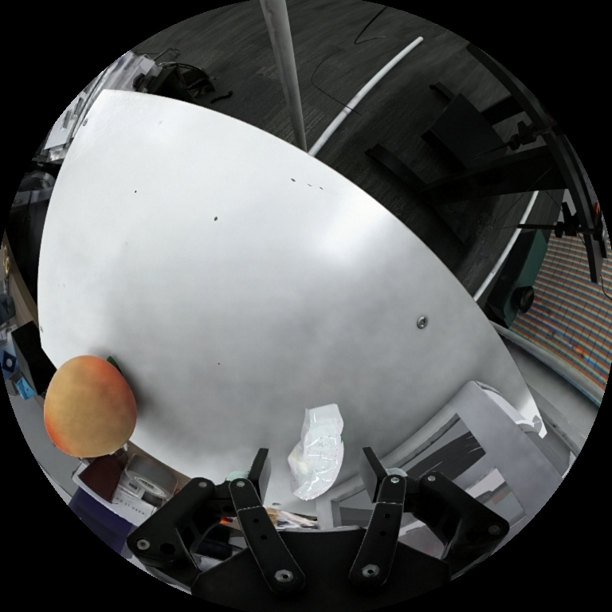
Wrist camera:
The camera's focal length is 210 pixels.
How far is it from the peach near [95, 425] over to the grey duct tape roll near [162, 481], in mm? ~350 mm
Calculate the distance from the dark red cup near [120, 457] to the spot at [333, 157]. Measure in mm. ~1186 mm
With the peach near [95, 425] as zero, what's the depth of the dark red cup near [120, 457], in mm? ~185 mm
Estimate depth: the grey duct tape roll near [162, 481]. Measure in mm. ~242 mm
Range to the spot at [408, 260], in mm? ~97 mm
